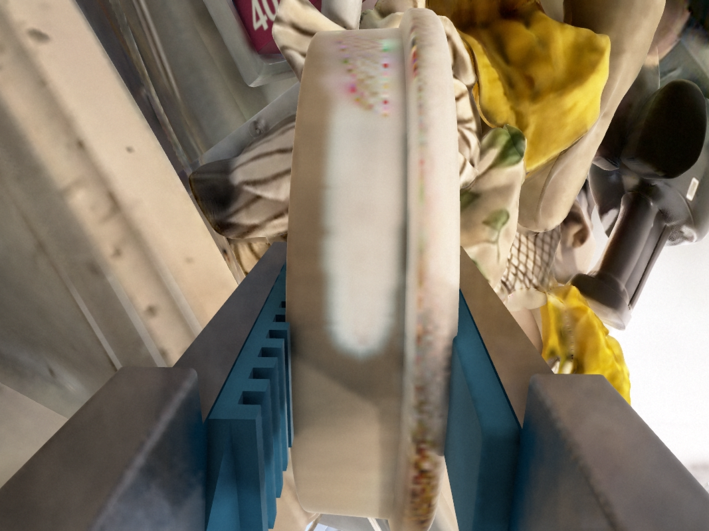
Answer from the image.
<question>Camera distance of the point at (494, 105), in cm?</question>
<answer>about 27.3 cm</answer>
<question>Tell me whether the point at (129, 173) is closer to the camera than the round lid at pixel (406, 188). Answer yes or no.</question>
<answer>no</answer>
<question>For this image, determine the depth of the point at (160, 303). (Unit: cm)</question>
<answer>about 23.1 cm</answer>
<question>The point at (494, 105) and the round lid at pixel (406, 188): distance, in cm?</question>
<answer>about 24.0 cm</answer>
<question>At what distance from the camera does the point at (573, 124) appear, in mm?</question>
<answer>about 270 mm</answer>
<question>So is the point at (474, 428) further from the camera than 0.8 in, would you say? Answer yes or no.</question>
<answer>yes</answer>
